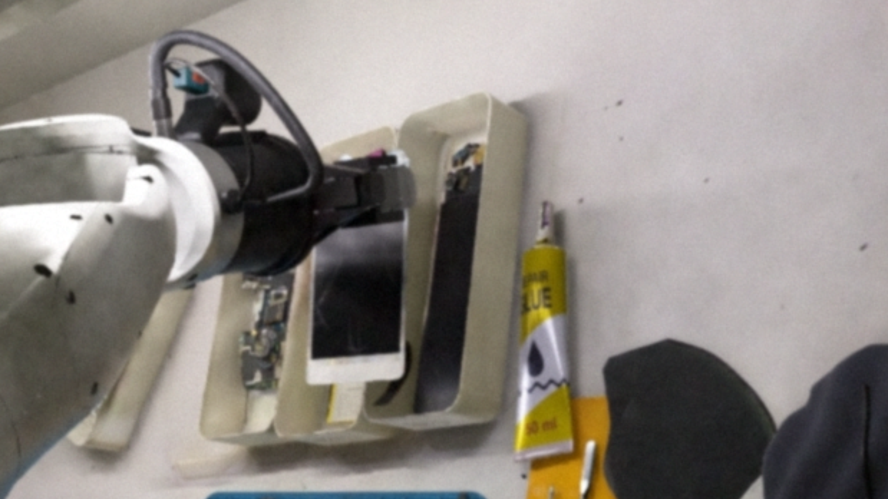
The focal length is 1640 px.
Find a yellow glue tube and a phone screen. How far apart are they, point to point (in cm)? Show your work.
Yellow glue tube: at (534, 400), depth ≈ 94.1 cm
Phone screen: at (365, 261), depth ≈ 99.4 cm
Offset across the image ≈ 12.4 cm
Depth offset = 99.4 − 94.1 = 5.3 cm
Straight-line distance = √(offset across the image² + depth offset²) = √(12.4² + 5.3²) = 13.5 cm
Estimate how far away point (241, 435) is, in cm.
110.2
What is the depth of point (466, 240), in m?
1.048
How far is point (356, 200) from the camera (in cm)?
88.8
